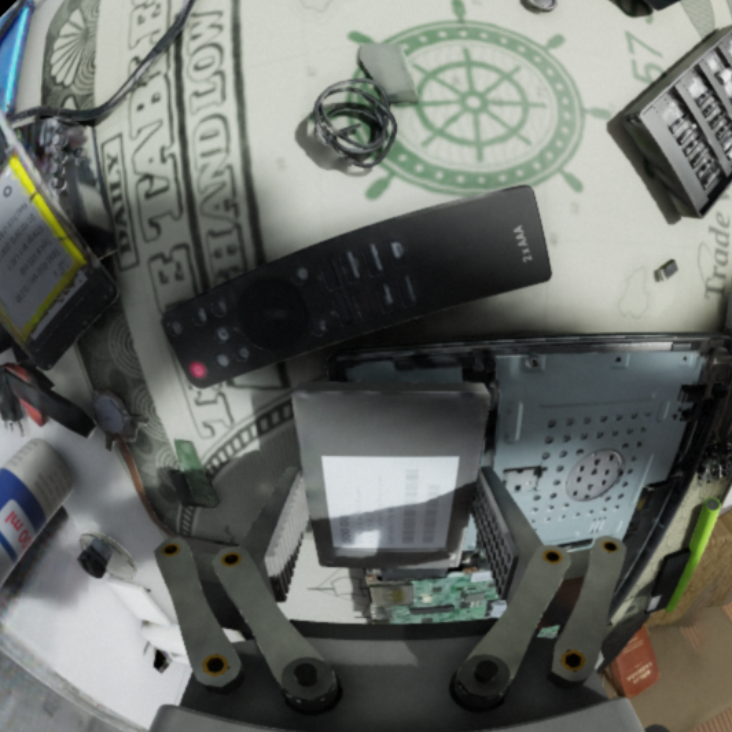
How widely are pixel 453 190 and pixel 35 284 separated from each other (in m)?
0.216

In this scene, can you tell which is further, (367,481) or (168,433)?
(168,433)

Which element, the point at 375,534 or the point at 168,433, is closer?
the point at 375,534

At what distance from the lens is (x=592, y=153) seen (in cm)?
13.0

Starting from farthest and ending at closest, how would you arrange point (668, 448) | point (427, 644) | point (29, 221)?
point (668, 448)
point (29, 221)
point (427, 644)

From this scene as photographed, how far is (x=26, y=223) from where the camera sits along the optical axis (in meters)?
0.124

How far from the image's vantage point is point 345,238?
0.139 meters

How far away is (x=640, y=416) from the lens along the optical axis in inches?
6.36

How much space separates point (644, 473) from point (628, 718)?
0.634 feet

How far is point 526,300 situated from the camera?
0.529ft

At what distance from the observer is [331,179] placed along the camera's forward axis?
14.5cm

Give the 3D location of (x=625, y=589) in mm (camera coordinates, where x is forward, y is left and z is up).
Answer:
(232, -236, -202)

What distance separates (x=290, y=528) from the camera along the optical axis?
0.117 m

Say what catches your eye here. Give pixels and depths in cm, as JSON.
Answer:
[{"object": "black remote control", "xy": [475, 232], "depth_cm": 13.5}, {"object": "screwdriver bit case", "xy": [673, 110], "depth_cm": 10.7}, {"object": "hard drive", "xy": [405, 451], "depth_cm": 13.4}]

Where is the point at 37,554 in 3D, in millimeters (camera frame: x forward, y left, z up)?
(202, 294, -157)

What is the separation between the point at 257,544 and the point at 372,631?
0.153ft

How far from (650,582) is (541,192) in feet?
1.297

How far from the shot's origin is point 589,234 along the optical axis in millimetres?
146
